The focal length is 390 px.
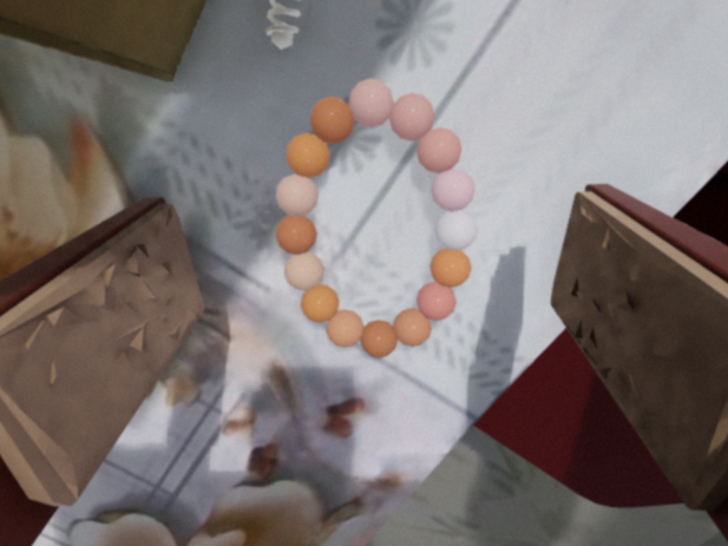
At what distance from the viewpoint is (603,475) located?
0.409 metres

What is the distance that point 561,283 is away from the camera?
0.068 meters

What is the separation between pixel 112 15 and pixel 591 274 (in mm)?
82

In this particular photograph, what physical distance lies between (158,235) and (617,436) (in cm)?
47.3

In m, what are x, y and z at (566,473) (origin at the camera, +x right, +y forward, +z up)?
(0.214, 0.410, -0.212)

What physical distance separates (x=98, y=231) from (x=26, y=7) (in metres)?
0.027

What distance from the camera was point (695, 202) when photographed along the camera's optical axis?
0.270 m

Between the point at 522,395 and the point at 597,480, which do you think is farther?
the point at 597,480

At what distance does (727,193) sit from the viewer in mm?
249

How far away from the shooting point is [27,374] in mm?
38

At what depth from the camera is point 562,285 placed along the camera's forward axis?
0.068m

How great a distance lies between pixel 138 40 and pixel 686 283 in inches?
3.41

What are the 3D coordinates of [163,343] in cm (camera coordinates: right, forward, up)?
(-3.2, 6.2, -1.1)

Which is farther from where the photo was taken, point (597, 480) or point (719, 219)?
point (597, 480)

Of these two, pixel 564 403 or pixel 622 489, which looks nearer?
pixel 564 403

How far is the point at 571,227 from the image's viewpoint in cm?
6.4

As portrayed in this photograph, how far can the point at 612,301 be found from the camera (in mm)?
52
